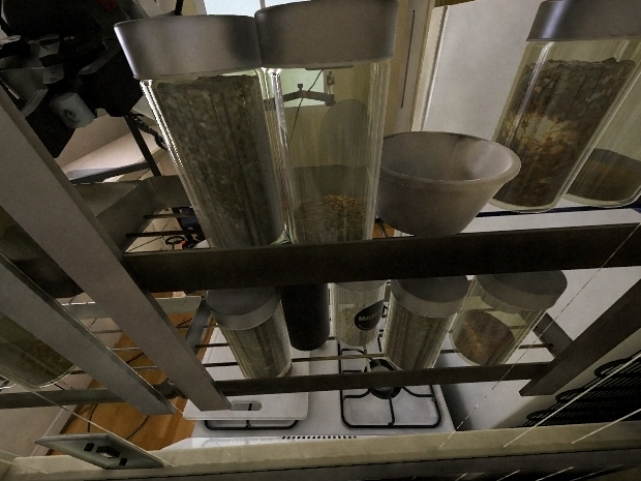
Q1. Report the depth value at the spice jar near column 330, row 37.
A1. around 64 mm

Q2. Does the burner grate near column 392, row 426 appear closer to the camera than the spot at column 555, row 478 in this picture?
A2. yep

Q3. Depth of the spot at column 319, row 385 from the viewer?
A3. around 191 mm

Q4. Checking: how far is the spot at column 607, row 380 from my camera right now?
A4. around 360 mm

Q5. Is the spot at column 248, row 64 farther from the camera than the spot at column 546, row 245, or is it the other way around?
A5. the spot at column 546, row 245

